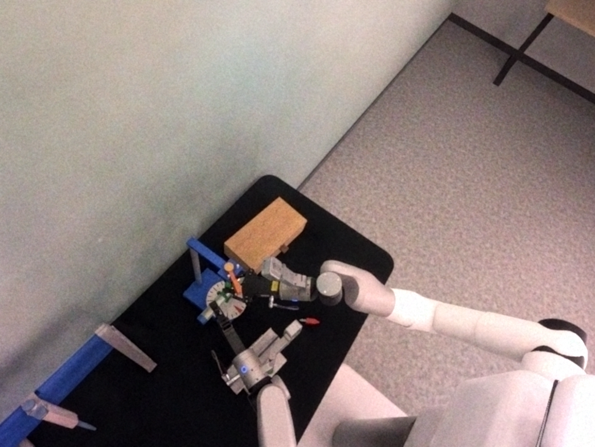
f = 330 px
Input: Could you estimate how far the stand at (205, 282) is from the camera? Answer in centimeters. Number only.
Output: 100.5
Input: what is distance of the spot at pixel (175, 142) to the camera
Answer in centimeters. Number only.
Output: 68.5
Input: Depth check: is the spot at pixel (211, 92) in front of the spot at pixel (172, 300) from the camera's point of view?
Output: Yes
Input: What is the distance between the camera and the spot at pixel (269, 189)? Answer in centimeters. Number only.
Output: 124.6
Input: What's the z-distance of the spot at pixel (321, 376) from the camera? Answer in centimeters. Number only.
Output: 96.0
Input: Which object, the spot at pixel (159, 246) or the spot at pixel (350, 374), has more distance to the camera?
Output: spot at pixel (350, 374)
